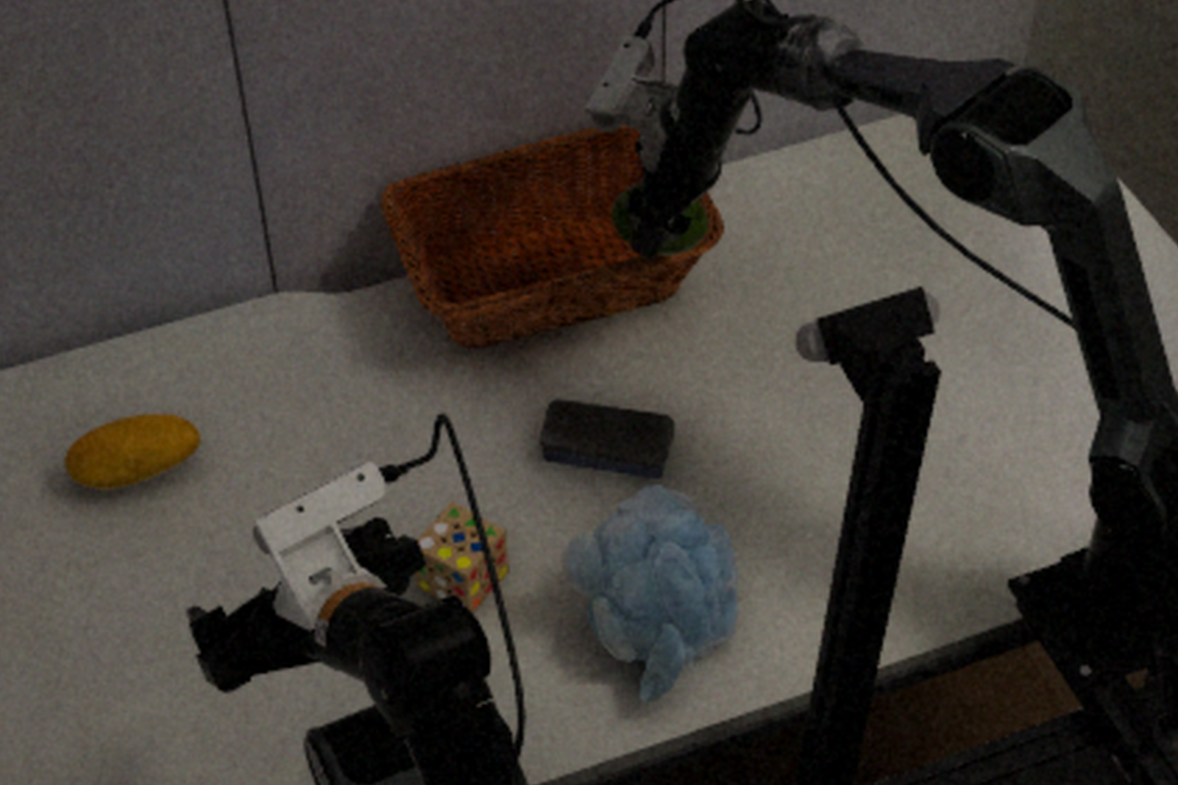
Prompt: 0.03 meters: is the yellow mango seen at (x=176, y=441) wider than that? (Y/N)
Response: Y

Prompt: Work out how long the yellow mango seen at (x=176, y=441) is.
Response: 0.12 meters

